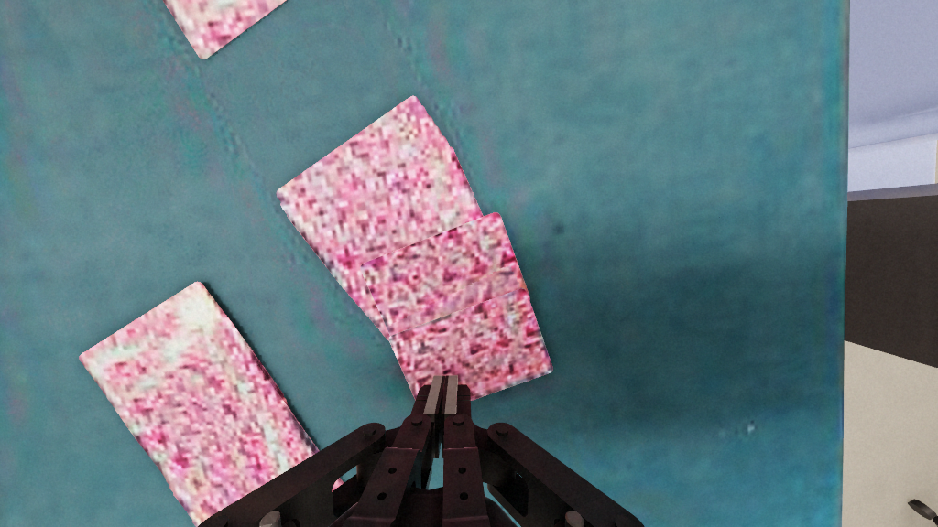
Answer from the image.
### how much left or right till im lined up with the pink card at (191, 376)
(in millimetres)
It comes to 154 mm left.

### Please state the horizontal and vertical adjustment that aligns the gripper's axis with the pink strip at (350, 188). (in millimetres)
Shift 53 mm left and 115 mm up.

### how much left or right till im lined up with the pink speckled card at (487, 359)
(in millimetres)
It comes to 25 mm right.

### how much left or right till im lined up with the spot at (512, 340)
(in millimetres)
It comes to 39 mm right.

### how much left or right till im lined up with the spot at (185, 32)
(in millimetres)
It comes to 137 mm left.

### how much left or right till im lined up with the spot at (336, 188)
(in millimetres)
It comes to 61 mm left.

